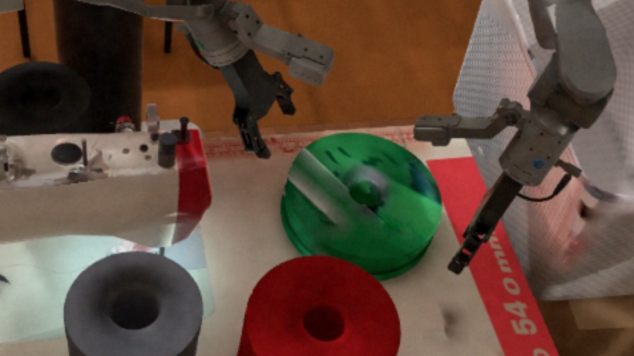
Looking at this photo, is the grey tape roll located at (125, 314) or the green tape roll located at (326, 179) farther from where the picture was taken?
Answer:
The green tape roll.
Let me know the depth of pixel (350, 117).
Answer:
236.0 cm.
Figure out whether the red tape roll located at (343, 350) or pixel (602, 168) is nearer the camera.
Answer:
The red tape roll located at (343, 350).
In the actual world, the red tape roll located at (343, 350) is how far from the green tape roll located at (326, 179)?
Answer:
29.4 cm.
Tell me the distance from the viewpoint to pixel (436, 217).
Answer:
109.8 cm.
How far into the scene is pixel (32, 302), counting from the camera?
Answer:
97.9 cm.
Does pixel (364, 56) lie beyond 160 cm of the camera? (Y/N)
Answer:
Y.
